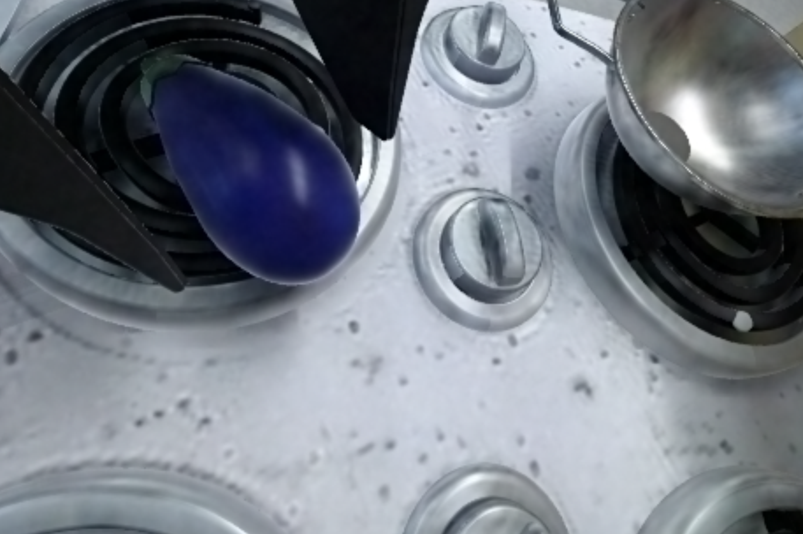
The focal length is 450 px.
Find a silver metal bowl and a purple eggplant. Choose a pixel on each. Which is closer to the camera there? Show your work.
Silver metal bowl: at (717, 132), depth ≈ 19.1 cm
Purple eggplant: at (239, 153), depth ≈ 9.8 cm
Comparison: 9.8 < 19.1
Closer: purple eggplant
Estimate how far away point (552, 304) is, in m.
0.169
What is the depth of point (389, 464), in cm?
13.5
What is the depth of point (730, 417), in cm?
17.0
